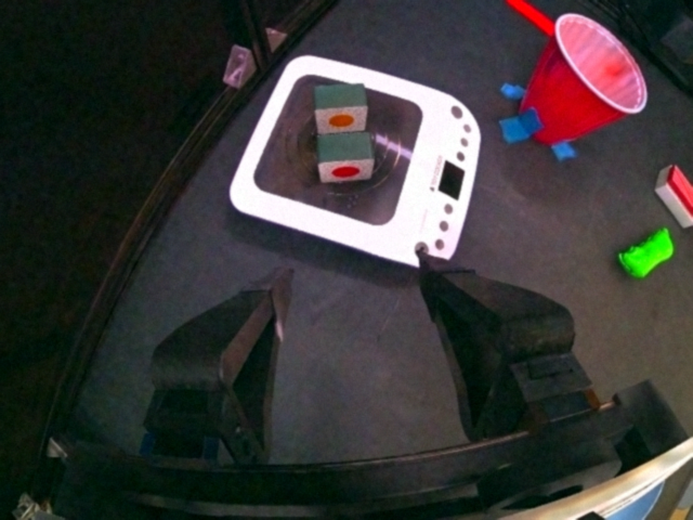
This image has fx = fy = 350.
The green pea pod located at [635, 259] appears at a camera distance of 25.6 cm.
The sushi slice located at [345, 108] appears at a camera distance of 22.7 cm.
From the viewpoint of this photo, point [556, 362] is 7.3 cm away.
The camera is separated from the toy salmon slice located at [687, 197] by 26.3 cm.
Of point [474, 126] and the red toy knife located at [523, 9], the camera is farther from the red toy knife located at [523, 9].
